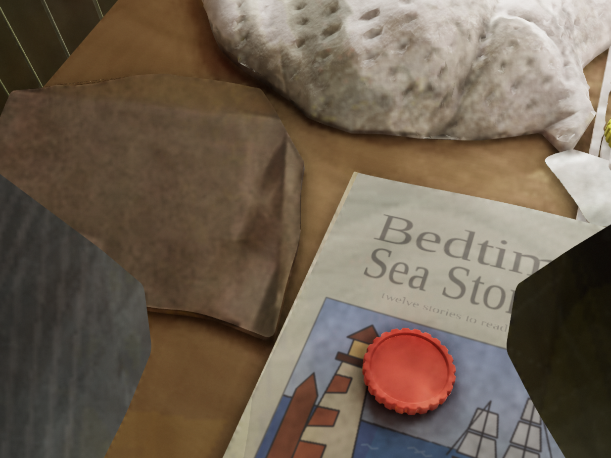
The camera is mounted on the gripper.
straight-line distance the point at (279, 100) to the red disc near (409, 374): 0.188 meters
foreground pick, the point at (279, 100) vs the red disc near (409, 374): The red disc near (409, 374)
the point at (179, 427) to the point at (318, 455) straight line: 0.064 meters
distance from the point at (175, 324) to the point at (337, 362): 0.080 meters
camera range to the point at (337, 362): 0.227 meters
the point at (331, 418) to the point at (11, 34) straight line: 0.961 meters
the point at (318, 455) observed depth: 0.208 meters
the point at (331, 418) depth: 0.215 meters
